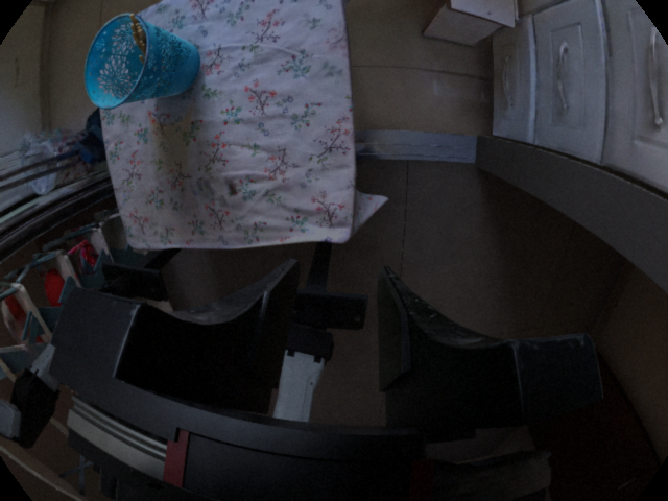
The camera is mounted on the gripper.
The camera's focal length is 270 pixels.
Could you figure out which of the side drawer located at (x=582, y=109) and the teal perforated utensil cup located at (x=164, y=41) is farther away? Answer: side drawer
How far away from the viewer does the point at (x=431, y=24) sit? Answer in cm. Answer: 50.2
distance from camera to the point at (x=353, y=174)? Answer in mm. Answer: 405
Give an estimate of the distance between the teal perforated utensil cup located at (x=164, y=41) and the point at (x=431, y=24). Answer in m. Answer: 0.640
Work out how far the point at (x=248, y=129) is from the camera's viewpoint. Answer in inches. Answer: 15.1
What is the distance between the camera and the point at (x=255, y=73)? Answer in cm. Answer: 34.1
